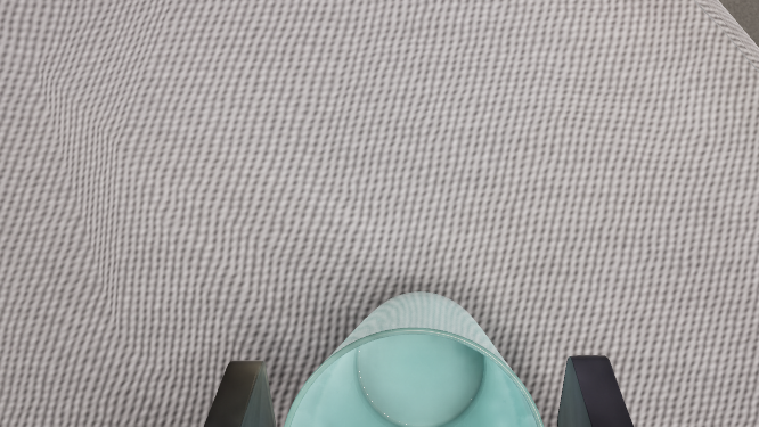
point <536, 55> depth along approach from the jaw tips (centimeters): 8
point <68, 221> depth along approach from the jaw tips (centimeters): 6
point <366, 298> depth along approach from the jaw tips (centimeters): 4
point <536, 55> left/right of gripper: right
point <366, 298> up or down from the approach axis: down
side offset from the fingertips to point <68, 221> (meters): left 0.10
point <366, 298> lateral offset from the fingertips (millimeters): left 15
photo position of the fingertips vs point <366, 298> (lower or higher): lower
